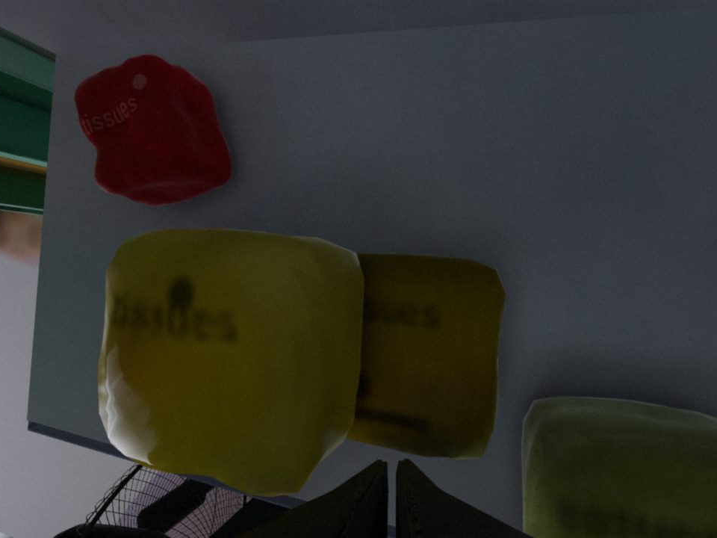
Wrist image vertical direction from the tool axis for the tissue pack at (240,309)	up
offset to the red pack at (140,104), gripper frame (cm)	left by 16.6, up by 9.3, forward by 18.1
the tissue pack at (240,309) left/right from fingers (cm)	left by 5.8
